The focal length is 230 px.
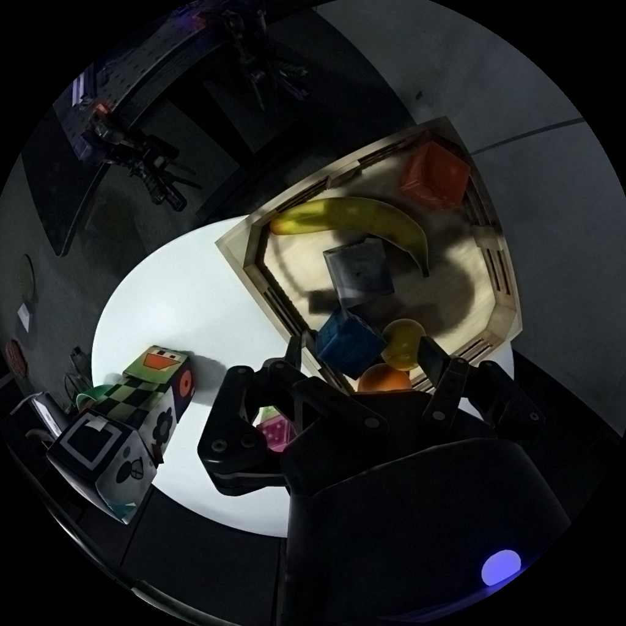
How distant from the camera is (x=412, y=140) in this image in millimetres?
191

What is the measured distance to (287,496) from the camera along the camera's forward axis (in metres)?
0.424

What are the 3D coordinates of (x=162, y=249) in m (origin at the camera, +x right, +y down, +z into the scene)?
(-0.194, -0.082, 0.246)

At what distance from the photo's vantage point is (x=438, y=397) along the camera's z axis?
0.254 ft

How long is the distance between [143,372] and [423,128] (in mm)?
419

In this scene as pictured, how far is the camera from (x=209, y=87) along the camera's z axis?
2.179ft

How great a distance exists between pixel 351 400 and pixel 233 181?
36.50 inches

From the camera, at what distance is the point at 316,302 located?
0.876 feet

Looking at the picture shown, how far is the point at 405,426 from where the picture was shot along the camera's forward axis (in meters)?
0.073

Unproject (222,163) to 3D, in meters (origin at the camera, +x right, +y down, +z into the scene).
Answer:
(-0.405, -0.666, 0.820)

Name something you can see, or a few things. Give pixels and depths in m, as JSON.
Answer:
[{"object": "blue toy block", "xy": [354, 352], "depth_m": 0.231}, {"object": "yellow toy banana", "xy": [397, 227], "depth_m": 0.207}, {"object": "red toy cube", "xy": [447, 176], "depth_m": 0.174}, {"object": "multicoloured toy cube", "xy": [157, 360], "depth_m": 0.256}, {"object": "patterned cube", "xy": [136, 400], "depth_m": 0.184}, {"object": "grey block", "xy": [355, 261], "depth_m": 0.203}]

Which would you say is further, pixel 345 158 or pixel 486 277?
pixel 486 277

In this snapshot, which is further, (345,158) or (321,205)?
(321,205)

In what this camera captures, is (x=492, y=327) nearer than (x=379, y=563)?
No

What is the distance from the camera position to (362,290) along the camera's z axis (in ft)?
0.700

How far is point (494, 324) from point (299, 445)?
0.339m

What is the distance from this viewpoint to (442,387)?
0.271 ft

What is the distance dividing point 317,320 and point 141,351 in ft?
0.932
